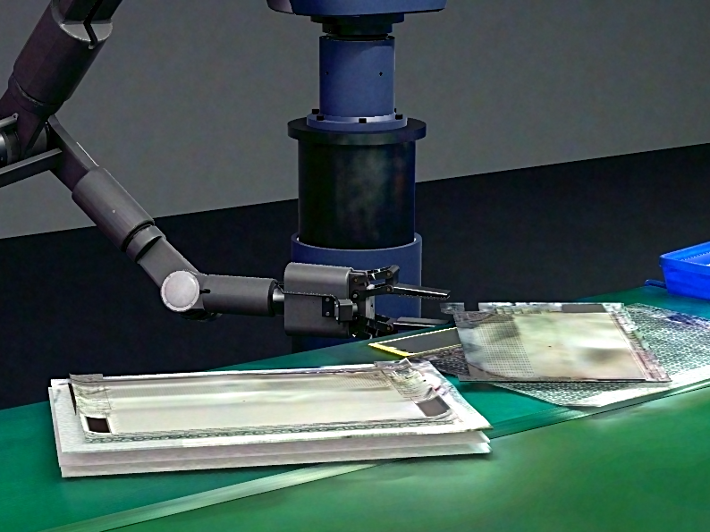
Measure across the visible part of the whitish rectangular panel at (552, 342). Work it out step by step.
Physical size ≈ 21.4 cm
Endpoints: (460, 342), (647, 342)
Size in the image = 647 − 460 = 187 px
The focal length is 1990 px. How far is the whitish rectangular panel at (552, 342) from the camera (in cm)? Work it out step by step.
Distance from the camera = focal length × physical size / size in the image = 1990 × 21.4 / 187 = 227.7 cm
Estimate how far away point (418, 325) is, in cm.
244.3
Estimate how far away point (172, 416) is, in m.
1.94
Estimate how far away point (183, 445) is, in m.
1.84
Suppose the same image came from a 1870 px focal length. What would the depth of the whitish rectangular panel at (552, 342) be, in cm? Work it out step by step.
Distance from the camera = focal length × physical size / size in the image = 1870 × 21.4 / 187 = 214.0 cm
